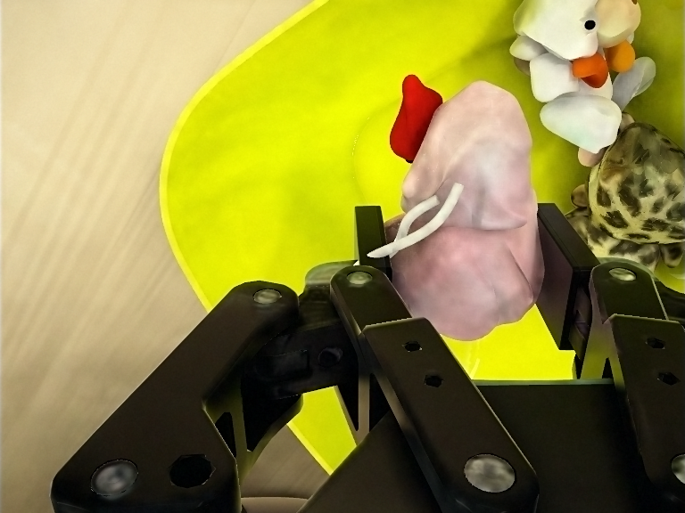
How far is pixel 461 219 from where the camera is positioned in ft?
0.48

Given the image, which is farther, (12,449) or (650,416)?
(12,449)

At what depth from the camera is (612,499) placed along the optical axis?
0.266ft

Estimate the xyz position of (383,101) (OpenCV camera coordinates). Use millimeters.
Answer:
(16, -59, 243)

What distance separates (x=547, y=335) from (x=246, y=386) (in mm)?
178

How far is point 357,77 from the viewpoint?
223mm

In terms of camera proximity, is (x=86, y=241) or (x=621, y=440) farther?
(x=86, y=241)

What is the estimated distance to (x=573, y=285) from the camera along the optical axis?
0.451 feet

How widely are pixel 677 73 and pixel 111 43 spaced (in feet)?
0.68

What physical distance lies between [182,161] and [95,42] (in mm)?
94

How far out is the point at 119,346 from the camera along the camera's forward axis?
0.30m

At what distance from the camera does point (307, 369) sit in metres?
0.13

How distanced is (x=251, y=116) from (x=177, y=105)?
62mm

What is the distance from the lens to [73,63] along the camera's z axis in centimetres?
24.7

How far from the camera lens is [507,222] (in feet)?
0.45

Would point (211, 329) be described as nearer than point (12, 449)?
Yes

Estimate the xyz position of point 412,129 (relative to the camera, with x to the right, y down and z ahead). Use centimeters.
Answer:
(1.6, -2.9, 14.5)
